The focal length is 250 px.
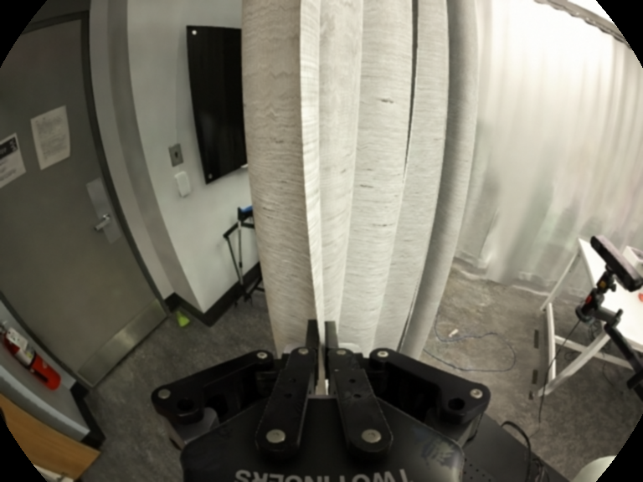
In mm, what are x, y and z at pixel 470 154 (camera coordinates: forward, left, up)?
(571, -405, 235)

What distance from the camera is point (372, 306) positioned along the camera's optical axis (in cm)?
39.4

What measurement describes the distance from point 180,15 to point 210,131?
69.2 cm

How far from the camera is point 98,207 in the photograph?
1034 millimetres

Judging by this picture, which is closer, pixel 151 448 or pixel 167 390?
pixel 167 390

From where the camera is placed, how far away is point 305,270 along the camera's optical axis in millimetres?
256

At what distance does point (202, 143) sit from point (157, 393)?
54.55 inches

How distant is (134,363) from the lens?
4.262 ft

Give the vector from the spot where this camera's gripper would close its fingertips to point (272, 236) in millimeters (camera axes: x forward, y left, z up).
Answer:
(95, 50, 65)

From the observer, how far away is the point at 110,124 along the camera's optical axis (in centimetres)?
94.0

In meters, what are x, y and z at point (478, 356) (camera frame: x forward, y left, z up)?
(1.398, -1.102, -0.814)

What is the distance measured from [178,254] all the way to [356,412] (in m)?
1.474

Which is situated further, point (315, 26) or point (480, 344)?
point (480, 344)

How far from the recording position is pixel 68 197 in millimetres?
842

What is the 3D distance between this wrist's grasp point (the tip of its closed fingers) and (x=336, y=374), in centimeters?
7.1

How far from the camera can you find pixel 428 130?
1.162 ft

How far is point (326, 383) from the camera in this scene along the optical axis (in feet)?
0.493

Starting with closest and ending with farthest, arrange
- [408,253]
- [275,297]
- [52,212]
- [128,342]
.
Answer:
[275,297]
[408,253]
[52,212]
[128,342]

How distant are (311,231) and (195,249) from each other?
1.502m

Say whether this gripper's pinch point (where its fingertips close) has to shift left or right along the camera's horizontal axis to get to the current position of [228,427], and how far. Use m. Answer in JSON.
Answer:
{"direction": "left", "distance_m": 0.029}

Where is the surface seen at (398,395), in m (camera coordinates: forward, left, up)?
(0.099, -0.036, -0.072)

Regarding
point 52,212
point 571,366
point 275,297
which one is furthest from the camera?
point 571,366

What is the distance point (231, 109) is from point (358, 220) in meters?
1.341

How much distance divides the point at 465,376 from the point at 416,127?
162.9 centimetres

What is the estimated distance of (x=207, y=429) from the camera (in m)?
0.061

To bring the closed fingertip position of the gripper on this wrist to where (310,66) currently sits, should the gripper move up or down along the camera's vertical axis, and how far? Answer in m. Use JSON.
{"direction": "up", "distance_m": 0.112}

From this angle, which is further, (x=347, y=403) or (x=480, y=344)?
(x=480, y=344)
